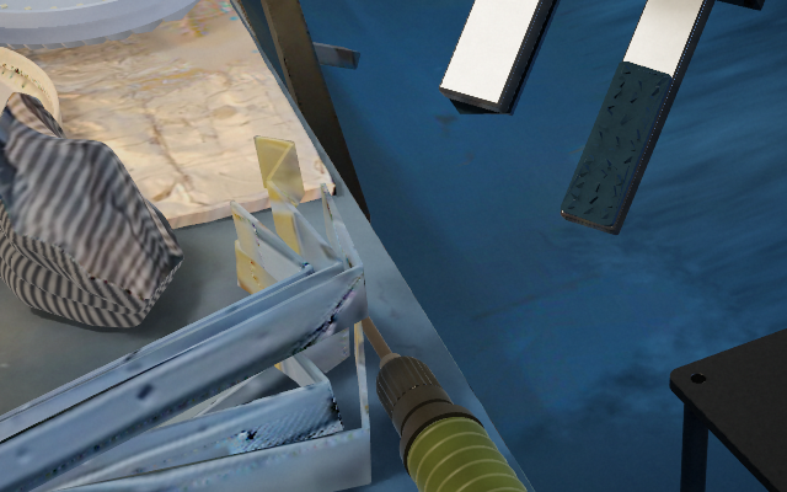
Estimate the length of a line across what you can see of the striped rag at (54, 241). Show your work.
Physical size ≈ 7.0 cm
Endpoints: (17, 297), (114, 152)
Size in pixels = sqrt((114 - 17)^2 + (297 - 152)^2) = 174 px
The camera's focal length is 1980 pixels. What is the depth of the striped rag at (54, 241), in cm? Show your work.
Depth = focal length * physical size / size in pixels = 1980 * 7.0 / 174 = 79.7 cm
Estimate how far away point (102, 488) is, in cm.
65.6
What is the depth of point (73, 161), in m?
0.77
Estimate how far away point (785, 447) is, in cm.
144.8
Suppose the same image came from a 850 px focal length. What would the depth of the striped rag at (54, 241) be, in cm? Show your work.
Depth = focal length * physical size / size in pixels = 850 * 7.0 / 174 = 34.2 cm
